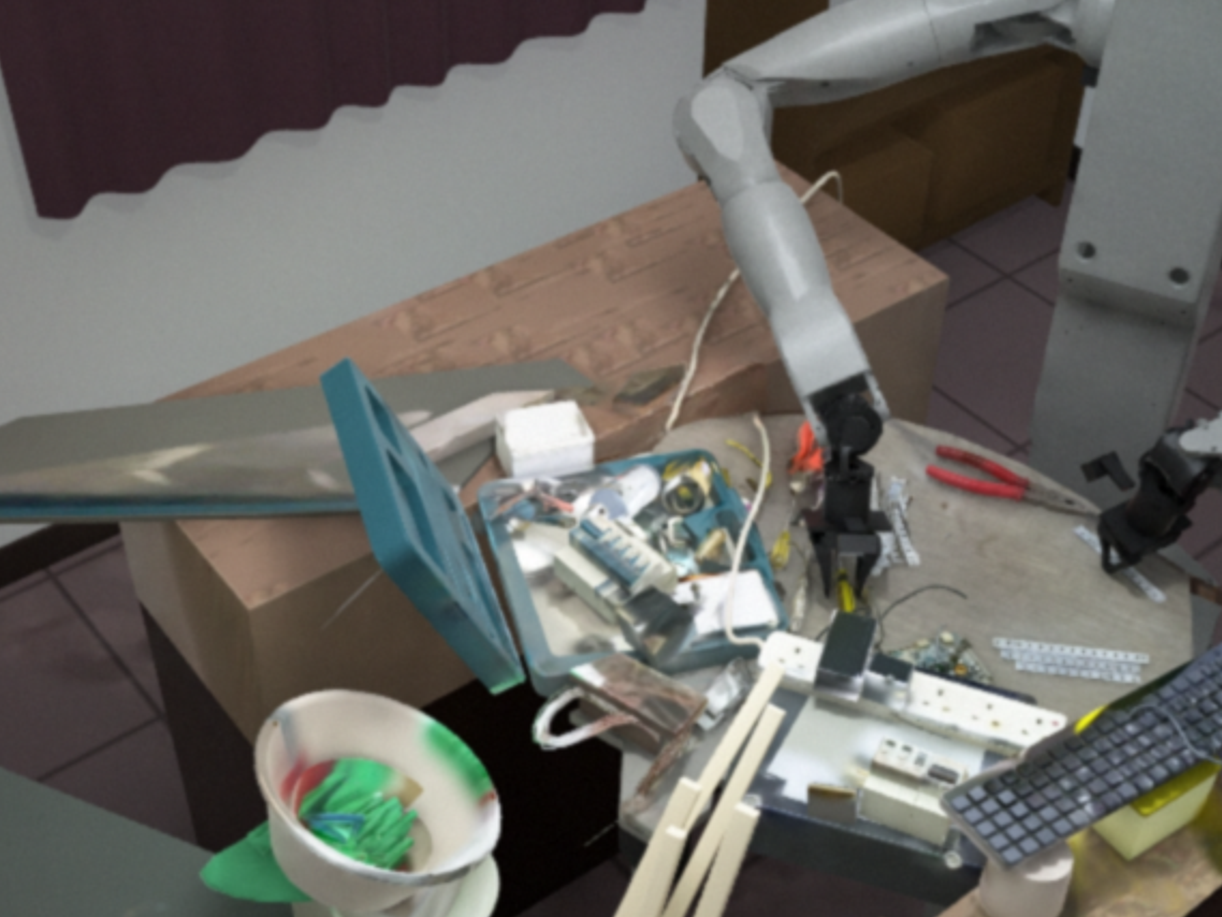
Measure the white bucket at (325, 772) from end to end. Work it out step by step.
Real size ≈ 25.1 cm
Endpoints: (255, 774), (478, 867)
Apparent size = √((478 − 255)² + (867 − 774)²) = 242 px
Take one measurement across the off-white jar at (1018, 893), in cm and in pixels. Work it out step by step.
Real size ≈ 8.8 cm
Endpoints: (981, 903), (1069, 881)
Apparent size = √((1069 − 981)² + (903 − 881)²) = 91 px
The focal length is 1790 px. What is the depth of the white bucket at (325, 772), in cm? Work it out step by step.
Depth = focal length × real size ÷ apparent size = 1790 × 25.1 ÷ 242 = 185.7 cm
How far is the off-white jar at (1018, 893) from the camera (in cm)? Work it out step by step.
Depth = focal length × real size ÷ apparent size = 1790 × 8.8 ÷ 91 = 173.1 cm
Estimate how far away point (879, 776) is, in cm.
184.7
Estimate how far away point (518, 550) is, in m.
2.243
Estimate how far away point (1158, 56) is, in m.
2.067
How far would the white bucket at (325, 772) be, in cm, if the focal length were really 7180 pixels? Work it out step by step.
Depth = focal length × real size ÷ apparent size = 7180 × 25.1 ÷ 242 = 744.7 cm
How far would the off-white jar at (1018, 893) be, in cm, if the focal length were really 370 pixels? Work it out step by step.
Depth = focal length × real size ÷ apparent size = 370 × 8.8 ÷ 91 = 35.8 cm
